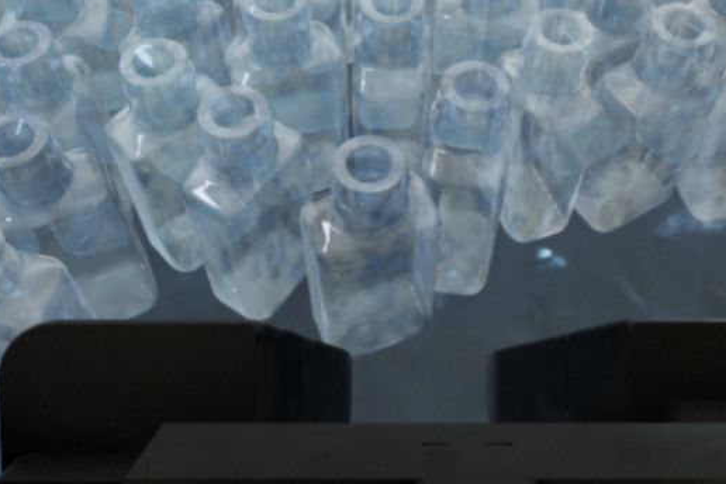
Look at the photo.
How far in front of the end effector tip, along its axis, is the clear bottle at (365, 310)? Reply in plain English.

About 7 cm.

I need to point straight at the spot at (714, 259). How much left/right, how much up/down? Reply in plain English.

Roughly 10 cm right and 0 cm up.

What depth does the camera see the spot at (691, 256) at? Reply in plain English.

About 28 cm.

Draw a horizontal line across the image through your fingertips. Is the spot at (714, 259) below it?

No.

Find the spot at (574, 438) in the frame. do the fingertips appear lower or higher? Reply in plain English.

In the frame, the fingertips appear higher than the spot at (574, 438).

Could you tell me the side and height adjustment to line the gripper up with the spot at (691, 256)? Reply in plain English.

Shift it 10 cm right and 0 cm up.

